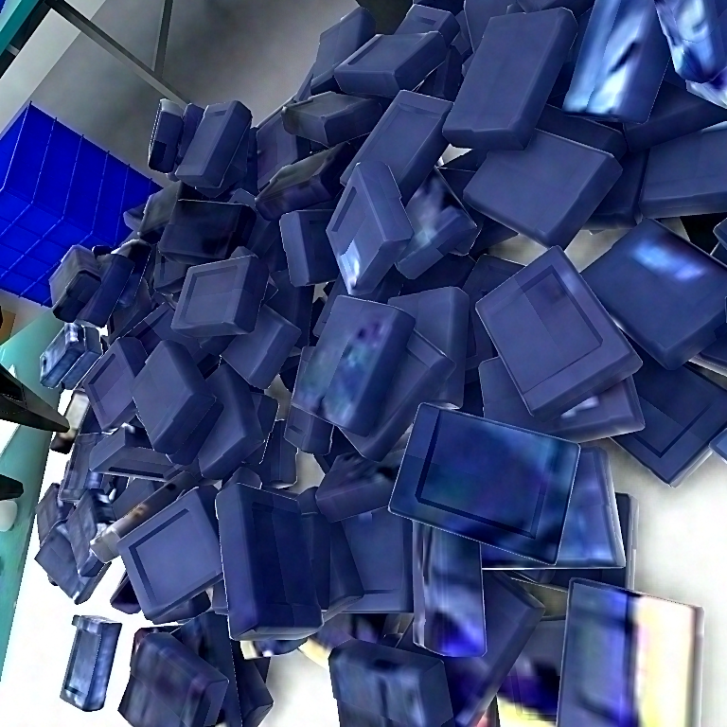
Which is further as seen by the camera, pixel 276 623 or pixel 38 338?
pixel 38 338

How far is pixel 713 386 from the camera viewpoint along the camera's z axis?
6.64 inches

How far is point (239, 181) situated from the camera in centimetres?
31.9

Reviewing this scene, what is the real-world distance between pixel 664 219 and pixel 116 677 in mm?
377

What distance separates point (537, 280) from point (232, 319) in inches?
4.92

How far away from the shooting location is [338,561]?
0.20 meters

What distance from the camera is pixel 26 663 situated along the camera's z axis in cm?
39.4

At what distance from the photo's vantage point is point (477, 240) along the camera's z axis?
0.23 metres

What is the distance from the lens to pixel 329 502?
207mm

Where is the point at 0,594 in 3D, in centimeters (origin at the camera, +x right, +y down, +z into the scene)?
(-30.8, 19.6, 46.0)

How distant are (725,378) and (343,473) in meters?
0.14

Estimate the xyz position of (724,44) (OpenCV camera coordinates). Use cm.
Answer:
(10.4, -9.2, 15.7)

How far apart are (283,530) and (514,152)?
159 millimetres

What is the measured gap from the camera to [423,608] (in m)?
0.17

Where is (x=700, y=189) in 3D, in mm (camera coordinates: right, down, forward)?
(112, -57, 180)

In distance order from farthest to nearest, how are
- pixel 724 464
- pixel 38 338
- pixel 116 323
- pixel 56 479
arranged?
pixel 38 338
pixel 56 479
pixel 116 323
pixel 724 464

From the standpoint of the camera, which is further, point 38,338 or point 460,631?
point 38,338

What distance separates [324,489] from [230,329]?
82 millimetres

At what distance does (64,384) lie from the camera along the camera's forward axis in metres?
0.45

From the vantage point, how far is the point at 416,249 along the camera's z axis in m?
0.21

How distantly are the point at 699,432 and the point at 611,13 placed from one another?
13.8cm

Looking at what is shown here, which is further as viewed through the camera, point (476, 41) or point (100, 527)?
point (100, 527)

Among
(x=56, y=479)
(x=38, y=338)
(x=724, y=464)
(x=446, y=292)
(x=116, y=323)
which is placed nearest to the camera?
(x=724, y=464)
